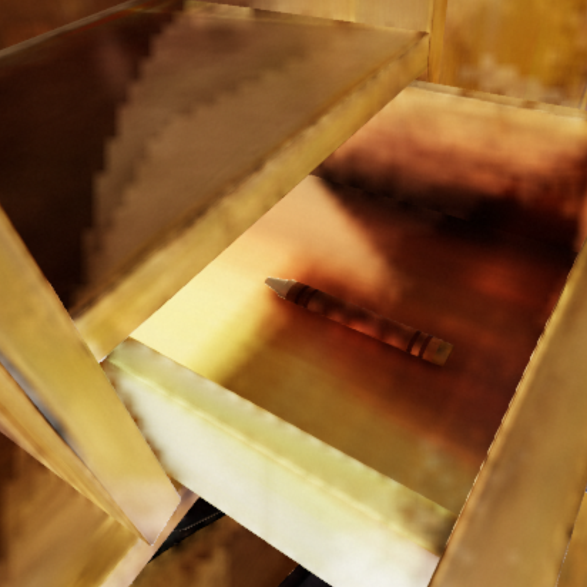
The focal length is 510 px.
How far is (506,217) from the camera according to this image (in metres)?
0.25

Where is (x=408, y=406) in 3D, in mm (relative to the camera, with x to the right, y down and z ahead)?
(42, 42, 188)

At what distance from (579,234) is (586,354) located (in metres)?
0.14

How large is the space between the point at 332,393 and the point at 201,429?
0.256 feet

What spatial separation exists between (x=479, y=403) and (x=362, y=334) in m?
0.05

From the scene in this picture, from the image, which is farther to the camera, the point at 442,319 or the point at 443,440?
the point at 442,319

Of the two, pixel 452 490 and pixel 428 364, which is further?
pixel 428 364

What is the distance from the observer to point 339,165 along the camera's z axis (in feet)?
0.94

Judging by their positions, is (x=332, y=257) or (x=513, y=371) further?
(x=332, y=257)

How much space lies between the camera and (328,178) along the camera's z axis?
29.8cm

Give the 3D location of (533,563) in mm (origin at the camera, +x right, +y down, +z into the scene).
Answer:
(41, 45, 86)

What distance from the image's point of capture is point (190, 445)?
14.1 cm

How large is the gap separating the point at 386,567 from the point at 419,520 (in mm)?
24

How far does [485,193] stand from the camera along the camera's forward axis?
0.25m

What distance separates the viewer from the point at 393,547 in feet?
0.34

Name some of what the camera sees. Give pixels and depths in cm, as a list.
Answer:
- orange stick [419, 339]: 20.2 cm

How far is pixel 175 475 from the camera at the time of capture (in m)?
0.17

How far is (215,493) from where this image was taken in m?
0.16
